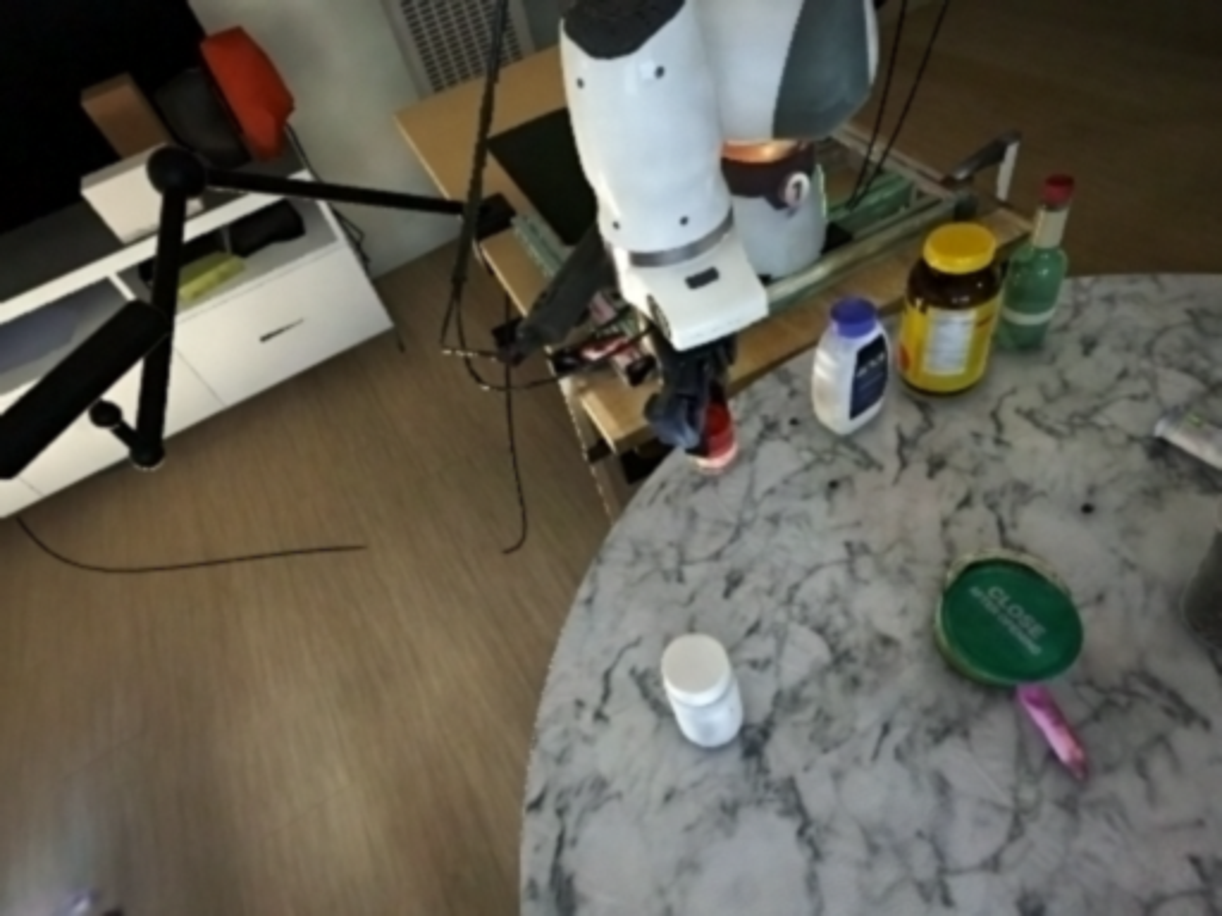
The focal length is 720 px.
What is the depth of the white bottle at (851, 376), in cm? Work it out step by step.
Physical size ≈ 7.3 cm
Edges: (811, 376), (887, 376)
Size in the image = 887 − 811 = 76 px
Depth = focal length × physical size ÷ size in the image = 720 × 7.3 ÷ 76 = 69.2 cm
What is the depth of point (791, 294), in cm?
90.3
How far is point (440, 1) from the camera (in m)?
2.07
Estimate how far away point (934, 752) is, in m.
0.52
